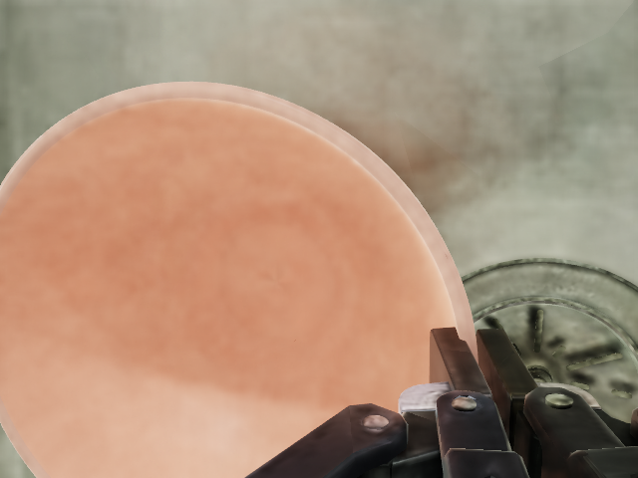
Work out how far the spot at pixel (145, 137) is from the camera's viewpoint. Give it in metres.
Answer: I'd say 0.197 m.
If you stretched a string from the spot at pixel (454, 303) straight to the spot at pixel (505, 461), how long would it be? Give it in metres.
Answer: Roughly 0.059 m.
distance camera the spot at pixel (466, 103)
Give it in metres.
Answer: Around 0.228 m.
